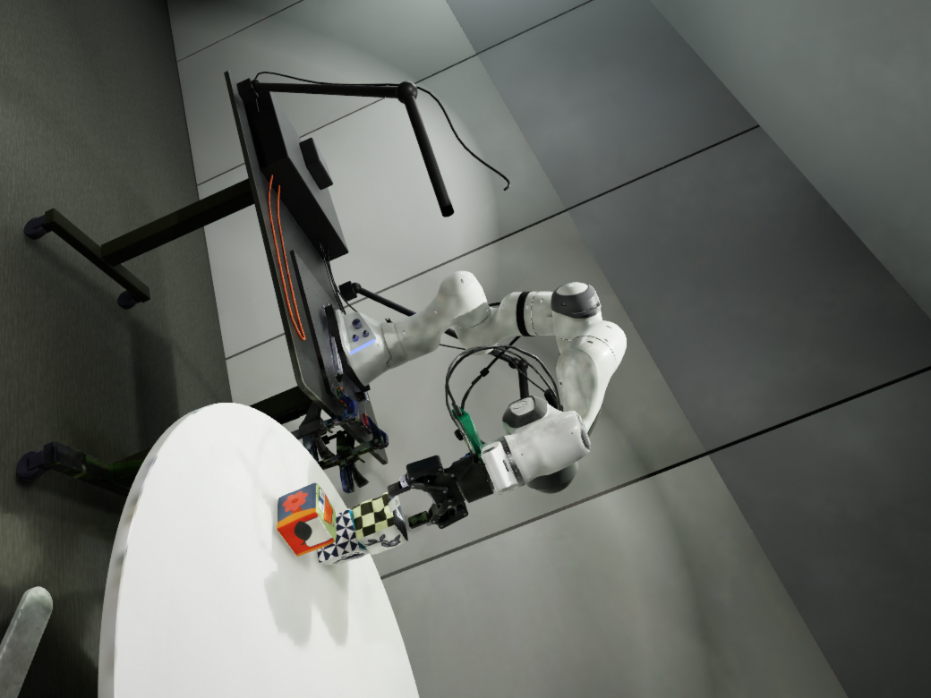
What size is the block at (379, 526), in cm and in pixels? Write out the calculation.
True size ~ 10.1 cm
Endpoints: (371, 499), (387, 549)
Size in pixels = sqrt((387 - 371)**2 + (549 - 499)**2) = 52 px
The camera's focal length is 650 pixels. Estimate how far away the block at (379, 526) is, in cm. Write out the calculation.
Distance from the camera = focal length * true size / size in pixels = 650 * 10.1 / 52 = 126.2 cm
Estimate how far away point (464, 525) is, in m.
2.420
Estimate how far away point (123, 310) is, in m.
2.383
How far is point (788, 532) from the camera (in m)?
2.113
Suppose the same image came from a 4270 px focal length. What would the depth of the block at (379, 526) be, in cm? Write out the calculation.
Distance from the camera = focal length * true size / size in pixels = 4270 * 10.1 / 52 = 829.4 cm
